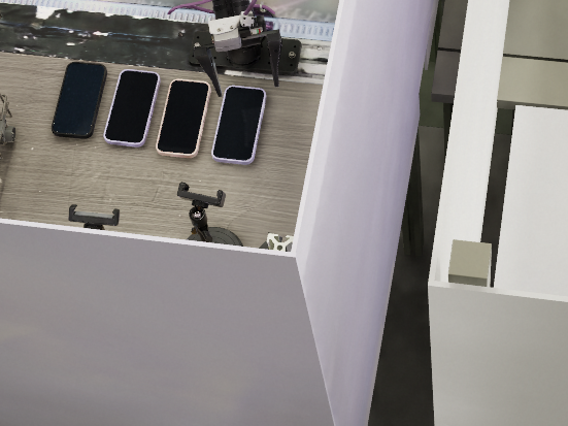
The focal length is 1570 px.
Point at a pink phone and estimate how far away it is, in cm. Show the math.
Pixel: (180, 108)
Endpoints: (163, 114), (203, 122)
Size in the image = √((203 − 163)² + (122 − 114)²) = 41 px
Actual size ≈ 7.7 cm
Depth = focal length × actual size ÷ size in the image = 1570 × 7.7 ÷ 41 = 294.9 cm
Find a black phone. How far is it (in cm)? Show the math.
Pixel: (87, 75)
Endpoints: (58, 95), (99, 105)
Size in the image = √((99 − 58)² + (105 − 95)²) = 42 px
Actual size ≈ 8.0 cm
Depth = focal length × actual size ÷ size in the image = 1570 × 8.0 ÷ 42 = 299.0 cm
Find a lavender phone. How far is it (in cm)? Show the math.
Pixel: (239, 130)
Endpoints: (218, 120), (259, 129)
Size in the image = √((259 − 218)² + (129 − 120)²) = 42 px
Actual size ≈ 7.6 cm
Depth = focal length × actual size ÷ size in the image = 1570 × 7.6 ÷ 42 = 284.1 cm
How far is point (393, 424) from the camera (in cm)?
329.3
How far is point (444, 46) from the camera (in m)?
2.808
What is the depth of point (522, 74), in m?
2.768
